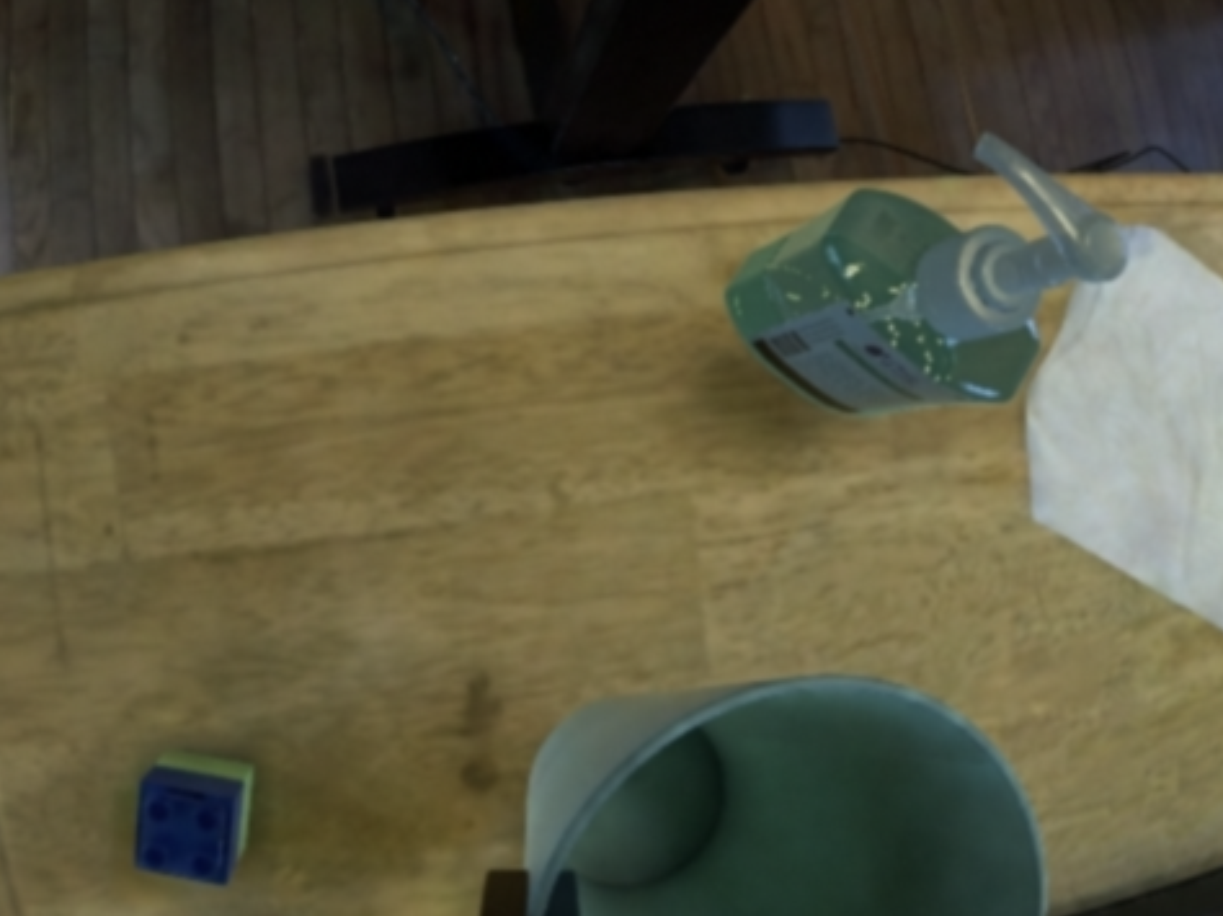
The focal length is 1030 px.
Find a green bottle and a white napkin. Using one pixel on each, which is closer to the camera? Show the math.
Green bottle: at (829, 305), depth ≈ 28.1 cm
White napkin: at (1146, 411), depth ≈ 38.2 cm
Compare the depths: 28.1 < 38.2
Answer: green bottle
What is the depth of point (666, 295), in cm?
36.1
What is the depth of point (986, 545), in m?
0.37
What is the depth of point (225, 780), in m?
0.32
